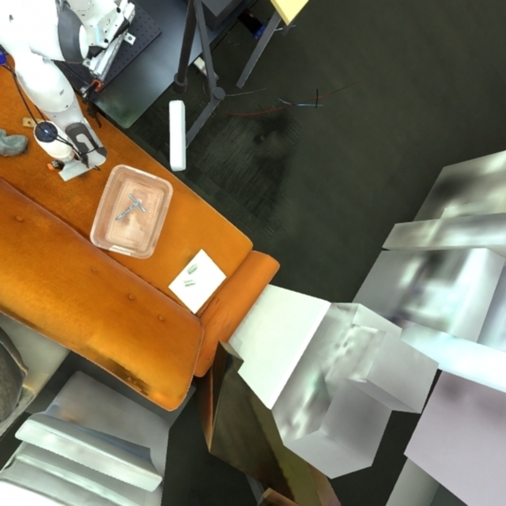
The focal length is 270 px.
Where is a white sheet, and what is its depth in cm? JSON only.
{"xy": [188, 294], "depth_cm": 152.7}
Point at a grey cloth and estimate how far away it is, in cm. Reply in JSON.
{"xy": [20, 146], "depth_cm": 120.6}
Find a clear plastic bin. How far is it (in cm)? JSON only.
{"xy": [141, 229], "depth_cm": 141.8}
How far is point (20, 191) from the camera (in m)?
1.260
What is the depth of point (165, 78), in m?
1.180
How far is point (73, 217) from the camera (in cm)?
132.8
